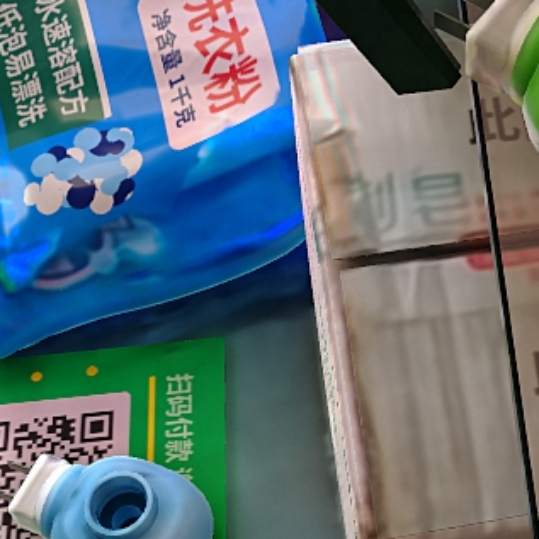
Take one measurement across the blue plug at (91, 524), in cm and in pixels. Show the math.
Actual span ≈ 8.0 cm
Edge pixels: (17, 523), (213, 527)
Span in the image = √((213 − 17)² + (527 − 523)²) = 196 px
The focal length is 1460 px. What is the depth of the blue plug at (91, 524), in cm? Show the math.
Distance from the camera = focal length × actual span / span in the image = 1460 × 8.0 / 196 = 59.6 cm
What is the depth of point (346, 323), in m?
0.469
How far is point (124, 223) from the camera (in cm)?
62.7
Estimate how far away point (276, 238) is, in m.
0.652
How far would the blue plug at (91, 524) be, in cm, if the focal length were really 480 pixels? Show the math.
Distance from the camera = focal length × actual span / span in the image = 480 × 8.0 / 196 = 19.6 cm
